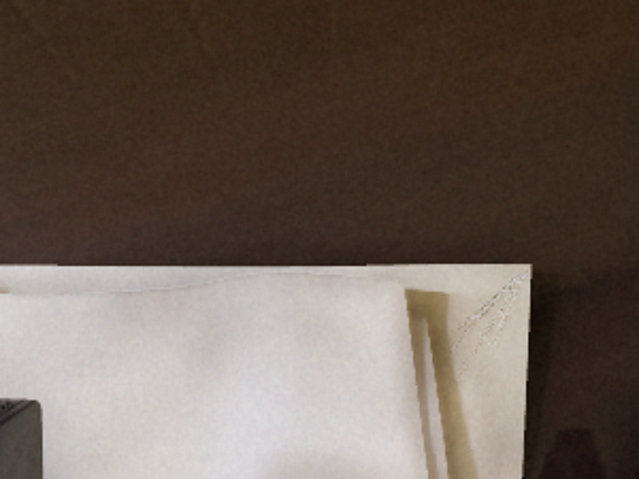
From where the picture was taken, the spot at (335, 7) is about fifteen centimetres away.
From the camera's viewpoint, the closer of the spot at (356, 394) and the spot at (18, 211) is the spot at (356, 394).
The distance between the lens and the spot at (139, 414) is twelve centimetres.
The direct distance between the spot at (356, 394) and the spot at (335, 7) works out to nine centimetres.
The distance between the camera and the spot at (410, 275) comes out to twelve centimetres.
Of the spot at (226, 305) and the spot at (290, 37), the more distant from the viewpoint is the spot at (290, 37).
